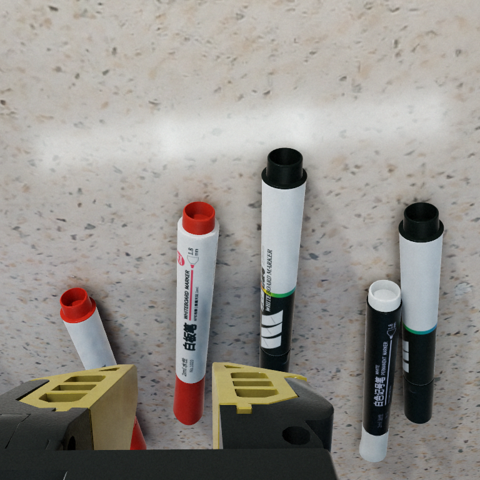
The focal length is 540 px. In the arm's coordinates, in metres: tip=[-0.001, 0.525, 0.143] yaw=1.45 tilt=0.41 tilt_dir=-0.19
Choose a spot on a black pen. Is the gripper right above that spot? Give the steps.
Black pen: at (375, 387)
Going straight down, the gripper lands at: (185, 271)
Error right in the picture ≈ 0.094 m
Error up in the picture ≈ -0.080 m
Picture right, in the arm's axes = (cos(yaw), sin(yaw)) = (cos(1.45), sin(1.45)) = (0.121, 0.993)
Picture up, in the arm's axes = (-sin(yaw), cos(yaw)) = (-0.993, 0.121)
Move = error right × picture right + error up × picture up = 0.094 × (0.121, 0.993) + (-0.080) × (-0.993, 0.121) = (0.091, 0.084) m
Goal = tip + move = (-0.001, 0.525) + (0.091, 0.084) = (0.090, 0.609) m
Distance to move = √(0.091² + 0.084²) = 0.124 m
Lined up (within 0.02 m)? 0.124 ≥ 0.02, so no
